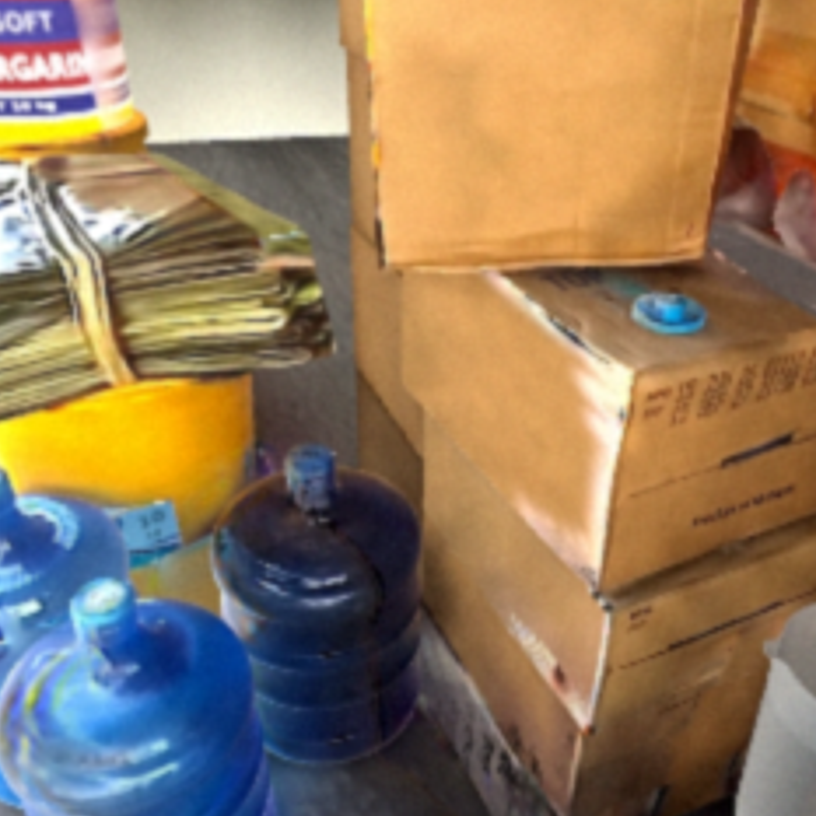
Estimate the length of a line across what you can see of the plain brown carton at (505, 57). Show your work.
True size ~ 30.1 cm
Opposite edges: (364, 49), (745, 71)
Apparent size = sqrt((745 - 364)**2 + (71 - 49)**2) = 382 px
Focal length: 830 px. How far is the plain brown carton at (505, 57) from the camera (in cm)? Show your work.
Distance from the camera = focal length * true size / apparent size = 830 * 30.1 / 382 = 65.4 cm
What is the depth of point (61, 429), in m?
1.06
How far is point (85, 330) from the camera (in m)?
0.91
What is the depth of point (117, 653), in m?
0.82
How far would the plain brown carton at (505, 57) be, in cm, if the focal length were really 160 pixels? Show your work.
Distance from the camera = focal length * true size / apparent size = 160 * 30.1 / 382 = 12.6 cm
